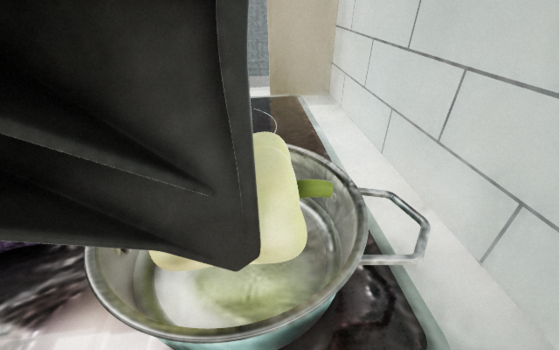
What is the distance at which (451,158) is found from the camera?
125 millimetres

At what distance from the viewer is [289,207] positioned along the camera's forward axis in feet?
0.245

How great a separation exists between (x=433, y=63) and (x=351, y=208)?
0.310ft

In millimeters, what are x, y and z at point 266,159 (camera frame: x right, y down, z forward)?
(-4, -5, 75)

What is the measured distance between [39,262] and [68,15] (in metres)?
0.124

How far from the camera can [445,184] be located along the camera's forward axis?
130mm

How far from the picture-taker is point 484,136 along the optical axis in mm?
106

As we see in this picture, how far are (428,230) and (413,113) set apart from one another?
0.289ft

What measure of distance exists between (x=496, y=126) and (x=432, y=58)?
0.053 meters

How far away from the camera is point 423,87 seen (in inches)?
5.55

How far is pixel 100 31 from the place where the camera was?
38 mm

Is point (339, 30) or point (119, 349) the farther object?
point (339, 30)

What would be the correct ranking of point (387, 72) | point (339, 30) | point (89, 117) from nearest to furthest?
1. point (89, 117)
2. point (387, 72)
3. point (339, 30)

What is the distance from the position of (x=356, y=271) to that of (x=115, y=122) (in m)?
0.100

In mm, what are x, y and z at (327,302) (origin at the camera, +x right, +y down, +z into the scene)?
(16, 42, 83)

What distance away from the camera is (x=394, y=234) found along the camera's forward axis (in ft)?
0.419

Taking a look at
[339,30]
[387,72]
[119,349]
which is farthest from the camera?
[339,30]

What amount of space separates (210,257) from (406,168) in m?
0.139

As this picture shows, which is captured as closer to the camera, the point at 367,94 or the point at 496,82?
the point at 496,82

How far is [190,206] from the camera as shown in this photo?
0.202 feet

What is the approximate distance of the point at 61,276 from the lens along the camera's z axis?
0.347 feet

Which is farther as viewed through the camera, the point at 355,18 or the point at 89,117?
the point at 355,18

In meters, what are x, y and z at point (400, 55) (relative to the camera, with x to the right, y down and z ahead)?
(0.077, -0.076, 0.159)
